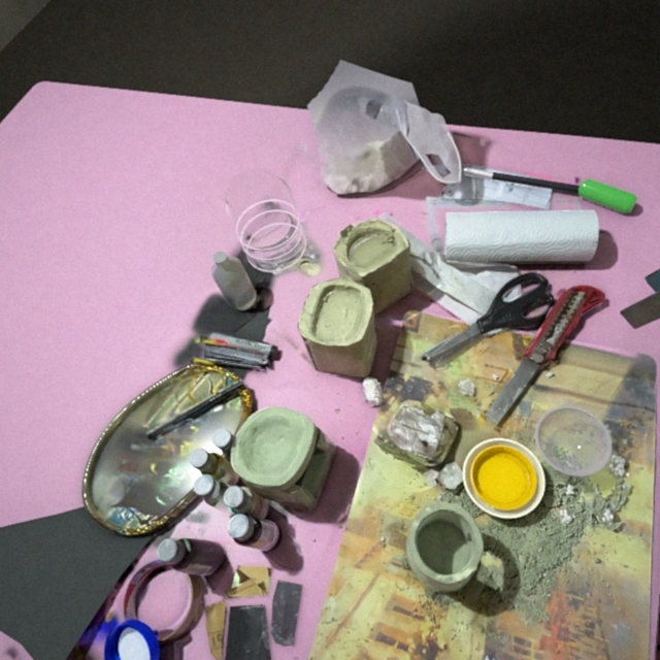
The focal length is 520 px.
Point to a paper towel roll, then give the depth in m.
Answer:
(520, 243), 0.652 m

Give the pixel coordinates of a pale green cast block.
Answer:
(324, 328)

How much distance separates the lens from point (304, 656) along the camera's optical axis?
51.2 centimetres

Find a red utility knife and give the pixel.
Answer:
(580, 298)

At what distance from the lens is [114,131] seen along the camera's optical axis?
3.159 feet

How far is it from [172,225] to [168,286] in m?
0.12

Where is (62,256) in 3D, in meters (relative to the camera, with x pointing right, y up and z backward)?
(-0.429, 0.118, -0.827)

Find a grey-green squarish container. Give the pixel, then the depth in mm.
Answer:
(273,447), 549 mm

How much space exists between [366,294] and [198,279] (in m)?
0.29

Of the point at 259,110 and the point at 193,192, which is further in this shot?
the point at 259,110

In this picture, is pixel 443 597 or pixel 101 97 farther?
pixel 101 97

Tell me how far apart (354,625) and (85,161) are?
0.87m

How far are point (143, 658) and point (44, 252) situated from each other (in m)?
0.62

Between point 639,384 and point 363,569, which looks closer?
point 363,569

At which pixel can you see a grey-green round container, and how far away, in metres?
(458, 540), 0.532 metres

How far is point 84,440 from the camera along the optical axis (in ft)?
2.17

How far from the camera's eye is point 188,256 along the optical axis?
2.585ft

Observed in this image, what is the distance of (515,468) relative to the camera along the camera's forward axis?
557mm

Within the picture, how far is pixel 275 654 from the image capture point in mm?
517

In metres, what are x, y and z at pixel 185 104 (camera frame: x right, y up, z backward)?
(-0.273, 0.424, -0.971)

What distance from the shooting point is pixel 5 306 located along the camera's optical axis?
0.79 m

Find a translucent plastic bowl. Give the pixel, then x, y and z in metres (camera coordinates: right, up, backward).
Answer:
(568, 421), at (0.264, -0.101, -0.571)

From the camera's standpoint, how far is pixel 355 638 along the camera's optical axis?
20.17 inches
